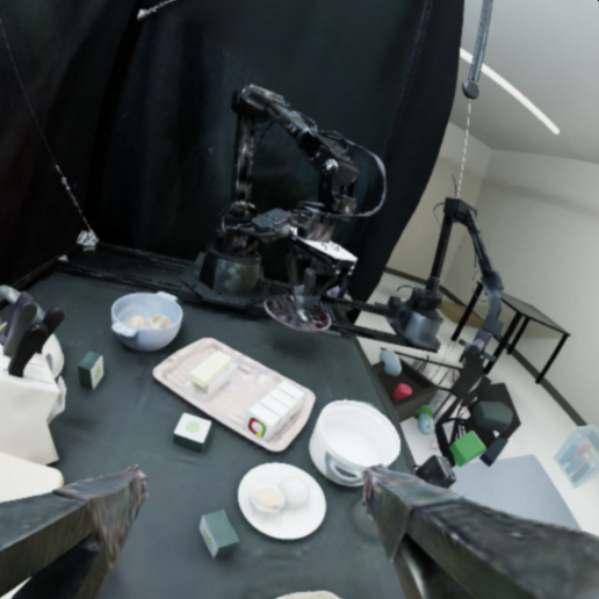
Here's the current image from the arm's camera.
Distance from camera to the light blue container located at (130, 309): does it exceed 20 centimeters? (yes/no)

yes

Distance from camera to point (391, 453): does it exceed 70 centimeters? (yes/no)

no

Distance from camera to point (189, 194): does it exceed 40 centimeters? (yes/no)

yes

